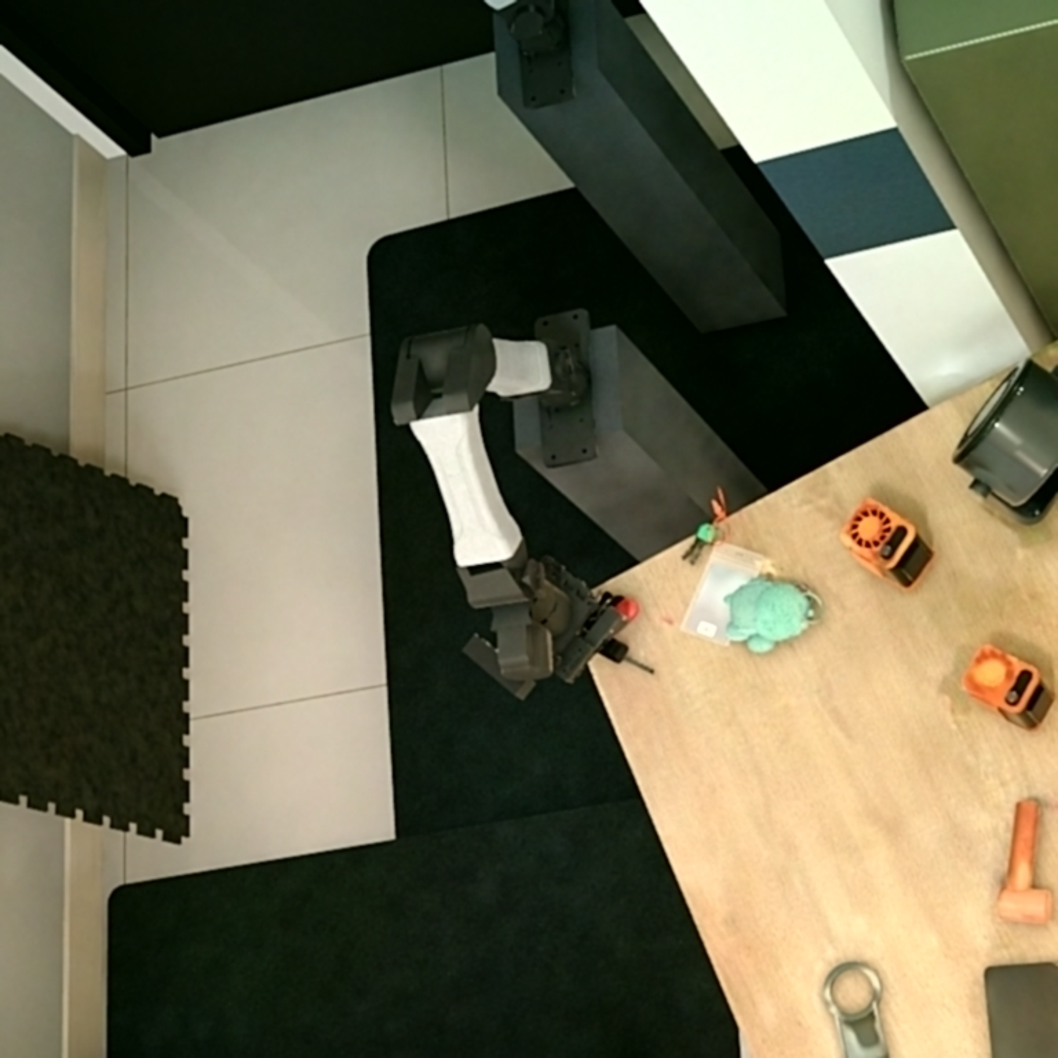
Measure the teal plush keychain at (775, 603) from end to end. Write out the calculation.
Real size ≈ 11.3 cm
Endpoints: (726, 630), (811, 585)
Size in the image = √((811 - 726)² + (630 - 585)²) = 96 px
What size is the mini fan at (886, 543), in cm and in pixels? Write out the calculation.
Real size ≈ 10.9 cm
Endpoints: (850, 519), (926, 570)
Size in the image = √((926 - 850)² + (570 - 519)²) = 92 px
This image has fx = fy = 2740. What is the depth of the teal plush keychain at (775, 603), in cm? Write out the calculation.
Depth = focal length · real size / size in the image = 2740 · 11.3 / 96 = 322.5 cm
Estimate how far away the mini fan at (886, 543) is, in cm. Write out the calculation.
Depth = focal length · real size / size in the image = 2740 · 10.9 / 92 = 324.6 cm
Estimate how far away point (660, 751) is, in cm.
322.5
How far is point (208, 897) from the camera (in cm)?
426.2
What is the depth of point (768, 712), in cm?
318.8
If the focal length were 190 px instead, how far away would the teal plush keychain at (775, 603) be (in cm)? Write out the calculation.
Depth = focal length · real size / size in the image = 190 · 11.3 / 96 = 22.4 cm
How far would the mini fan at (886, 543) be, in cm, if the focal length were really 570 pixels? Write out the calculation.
Depth = focal length · real size / size in the image = 570 · 10.9 / 92 = 67.5 cm
